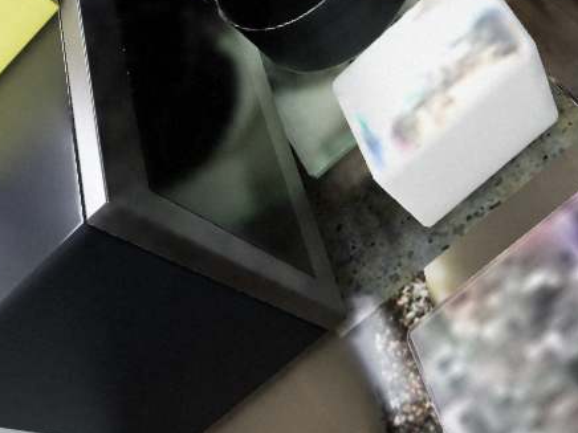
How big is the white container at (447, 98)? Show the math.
Actual span ≈ 16.3 cm
Edges: (366, 162), (524, 28)
Span in pixels = √((524 - 366)² + (162 - 28)²) = 207 px
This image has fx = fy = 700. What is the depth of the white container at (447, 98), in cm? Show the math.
Distance = focal length × actual span / span in pixels = 700 × 16.3 / 207 = 55.1 cm
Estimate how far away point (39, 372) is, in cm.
52.4
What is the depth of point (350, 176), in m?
0.726
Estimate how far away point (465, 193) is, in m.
0.638
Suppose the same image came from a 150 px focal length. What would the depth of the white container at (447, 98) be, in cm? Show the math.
Distance = focal length × actual span / span in pixels = 150 × 16.3 / 207 = 11.8 cm
